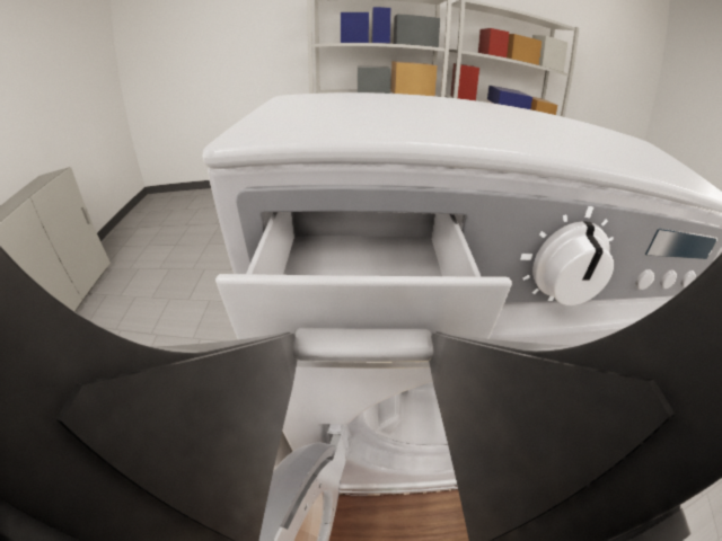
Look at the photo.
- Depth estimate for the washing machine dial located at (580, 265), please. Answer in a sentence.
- I'd estimate 13.1 centimeters.
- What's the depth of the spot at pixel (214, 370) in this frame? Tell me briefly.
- 5.0 centimeters from the camera.
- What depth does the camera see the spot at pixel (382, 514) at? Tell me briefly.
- Somewhere near 37.1 centimeters.
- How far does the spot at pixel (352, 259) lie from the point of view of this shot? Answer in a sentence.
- Its depth is about 17.3 centimeters.
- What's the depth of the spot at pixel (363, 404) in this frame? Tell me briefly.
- Depth: 21.7 centimeters.
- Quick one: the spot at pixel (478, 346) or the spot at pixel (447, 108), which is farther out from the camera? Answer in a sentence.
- The spot at pixel (447, 108) is farther.
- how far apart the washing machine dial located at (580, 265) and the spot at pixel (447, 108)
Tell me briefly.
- Around 12.3 centimeters.
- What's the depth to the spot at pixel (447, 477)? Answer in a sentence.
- The spot at pixel (447, 477) sits about 36.8 centimeters away.
